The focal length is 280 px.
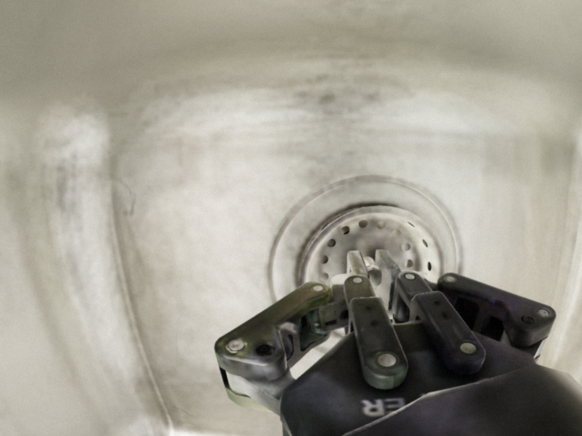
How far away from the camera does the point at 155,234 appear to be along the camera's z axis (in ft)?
0.53

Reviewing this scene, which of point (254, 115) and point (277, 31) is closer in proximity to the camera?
point (277, 31)

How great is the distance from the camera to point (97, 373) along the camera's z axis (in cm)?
15.9

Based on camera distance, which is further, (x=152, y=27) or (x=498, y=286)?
(x=498, y=286)

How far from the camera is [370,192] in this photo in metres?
0.15

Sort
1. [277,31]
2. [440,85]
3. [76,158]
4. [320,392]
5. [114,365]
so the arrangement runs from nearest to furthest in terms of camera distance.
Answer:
[320,392] → [277,31] → [440,85] → [76,158] → [114,365]

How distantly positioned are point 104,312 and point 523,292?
0.30 metres

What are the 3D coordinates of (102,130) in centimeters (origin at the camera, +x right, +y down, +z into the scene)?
(-12.1, -5.3, 14.7)

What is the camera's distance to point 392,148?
0.469 ft

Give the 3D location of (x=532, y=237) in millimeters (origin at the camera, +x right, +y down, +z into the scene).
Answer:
(167, 17, 145)

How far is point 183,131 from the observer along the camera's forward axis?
0.485 feet

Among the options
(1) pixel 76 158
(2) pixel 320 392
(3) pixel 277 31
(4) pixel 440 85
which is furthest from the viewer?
(1) pixel 76 158

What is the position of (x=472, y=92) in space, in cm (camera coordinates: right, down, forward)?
(9.9, -6.8, 12.1)

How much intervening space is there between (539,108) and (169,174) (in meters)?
0.23

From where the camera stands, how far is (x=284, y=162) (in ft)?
0.49

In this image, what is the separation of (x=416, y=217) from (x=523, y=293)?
120 millimetres

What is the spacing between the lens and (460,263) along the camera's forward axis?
0.15m

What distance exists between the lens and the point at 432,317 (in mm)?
82

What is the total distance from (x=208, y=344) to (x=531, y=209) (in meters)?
0.24

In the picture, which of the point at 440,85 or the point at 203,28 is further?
the point at 440,85

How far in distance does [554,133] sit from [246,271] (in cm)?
22.8

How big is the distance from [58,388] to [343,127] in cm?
24.6

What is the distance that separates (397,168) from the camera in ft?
0.48
